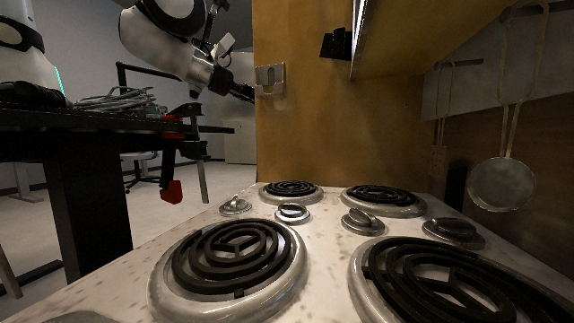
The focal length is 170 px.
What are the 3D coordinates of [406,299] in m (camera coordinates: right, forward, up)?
(0.075, 0.109, -0.086)

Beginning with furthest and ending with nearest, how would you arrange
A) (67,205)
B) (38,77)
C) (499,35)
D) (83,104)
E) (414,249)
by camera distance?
(38,77) → (83,104) → (67,205) → (499,35) → (414,249)

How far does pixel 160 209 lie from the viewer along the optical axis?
1.711m

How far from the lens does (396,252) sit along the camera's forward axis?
14.7 cm

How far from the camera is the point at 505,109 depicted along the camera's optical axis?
0.133 meters

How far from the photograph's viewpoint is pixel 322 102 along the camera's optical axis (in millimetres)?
397

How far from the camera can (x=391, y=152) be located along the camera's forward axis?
369mm

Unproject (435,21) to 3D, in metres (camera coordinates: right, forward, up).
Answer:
(0.158, 0.186, 0.150)

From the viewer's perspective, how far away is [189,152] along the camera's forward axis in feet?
1.249

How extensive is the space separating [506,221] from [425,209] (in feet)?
0.248

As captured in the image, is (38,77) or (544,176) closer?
(544,176)

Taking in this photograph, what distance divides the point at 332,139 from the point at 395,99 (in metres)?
0.147

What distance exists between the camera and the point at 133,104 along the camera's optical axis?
1.129 feet

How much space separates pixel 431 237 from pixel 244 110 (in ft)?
2.115

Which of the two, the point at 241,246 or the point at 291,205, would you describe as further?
the point at 291,205

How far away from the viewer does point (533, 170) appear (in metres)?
0.169

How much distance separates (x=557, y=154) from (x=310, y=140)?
0.321 m
